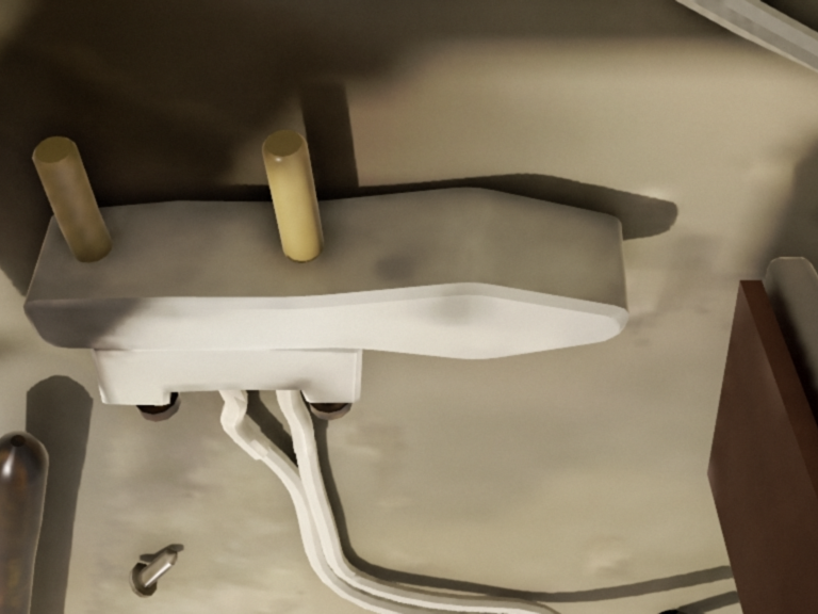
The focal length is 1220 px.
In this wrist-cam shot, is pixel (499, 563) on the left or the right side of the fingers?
right

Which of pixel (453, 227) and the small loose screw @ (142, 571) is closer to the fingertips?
pixel (453, 227)

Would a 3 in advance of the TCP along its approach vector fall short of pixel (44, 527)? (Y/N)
N

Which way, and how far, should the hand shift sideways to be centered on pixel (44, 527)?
left: 2.0 in

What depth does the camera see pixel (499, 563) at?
7.8 in

